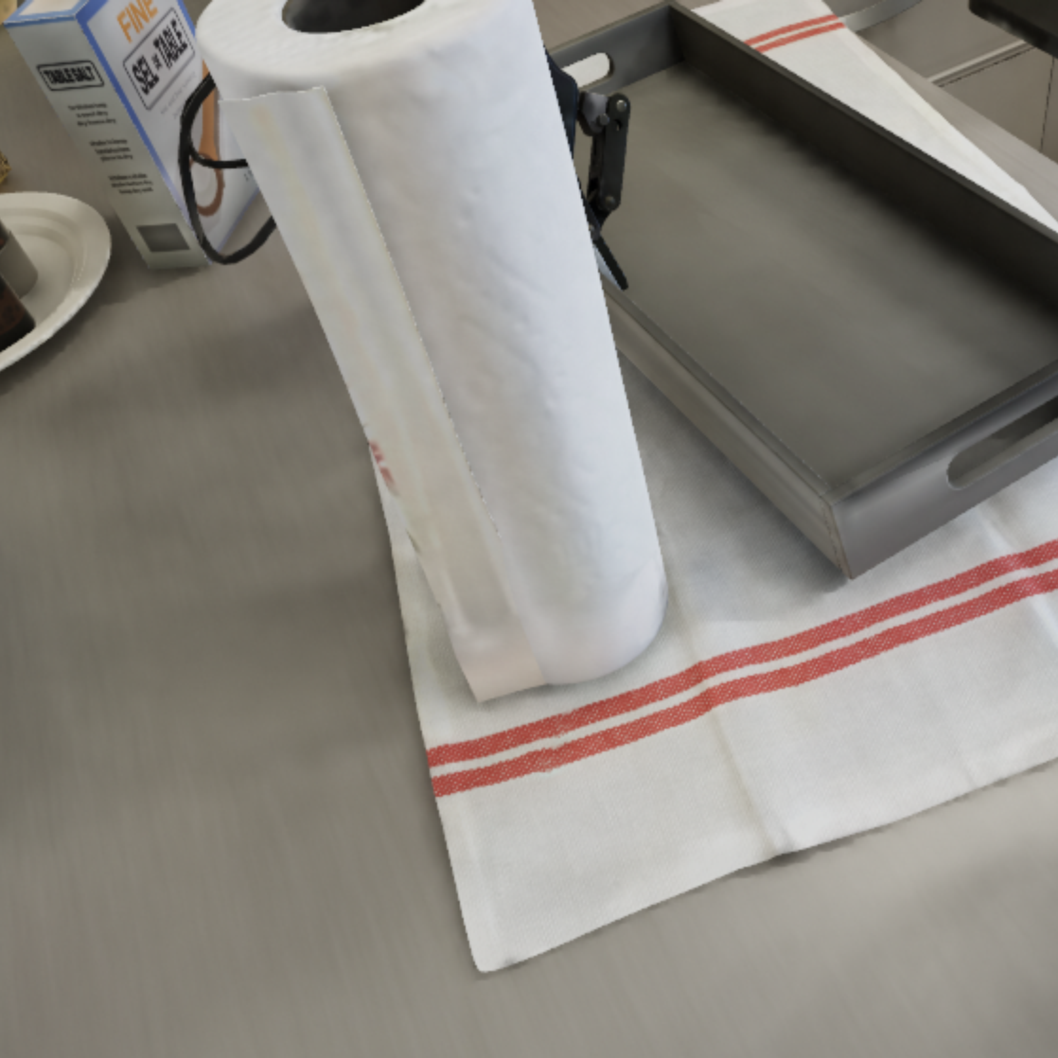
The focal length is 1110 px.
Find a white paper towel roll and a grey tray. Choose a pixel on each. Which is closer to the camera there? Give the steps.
White paper towel roll: pixel (479, 313), depth ≈ 33.6 cm
Grey tray: pixel (758, 212), depth ≈ 65.5 cm
Depths: 33.6 < 65.5
Closer to the camera: white paper towel roll
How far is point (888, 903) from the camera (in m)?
0.410
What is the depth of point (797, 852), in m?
0.427
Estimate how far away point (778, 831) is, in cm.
42.7
